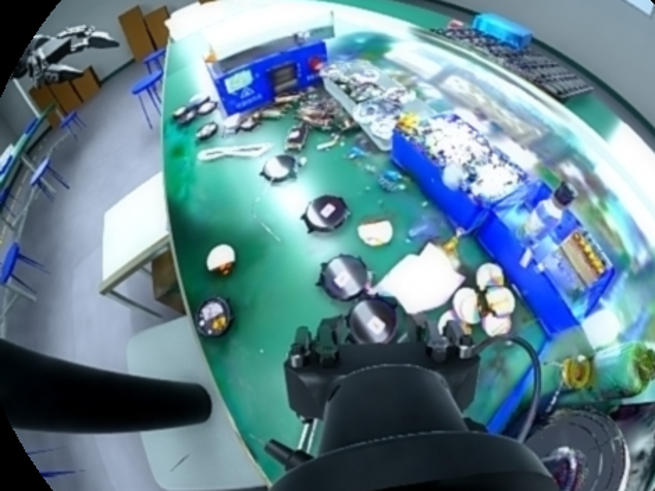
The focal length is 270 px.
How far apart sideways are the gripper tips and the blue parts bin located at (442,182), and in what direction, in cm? right: 7.6 cm
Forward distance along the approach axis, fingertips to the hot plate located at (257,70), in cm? 14.0 cm
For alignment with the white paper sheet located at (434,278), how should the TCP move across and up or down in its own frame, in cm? right: 6.2 cm / up: 2.9 cm
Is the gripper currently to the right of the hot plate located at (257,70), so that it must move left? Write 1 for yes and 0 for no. 1
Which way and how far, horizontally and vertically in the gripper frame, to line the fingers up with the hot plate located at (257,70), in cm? left: 18.1 cm / up: 35.4 cm
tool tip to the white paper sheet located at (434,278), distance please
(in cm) 7.3 cm
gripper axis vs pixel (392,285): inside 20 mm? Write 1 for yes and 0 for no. 0
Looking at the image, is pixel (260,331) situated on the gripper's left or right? left
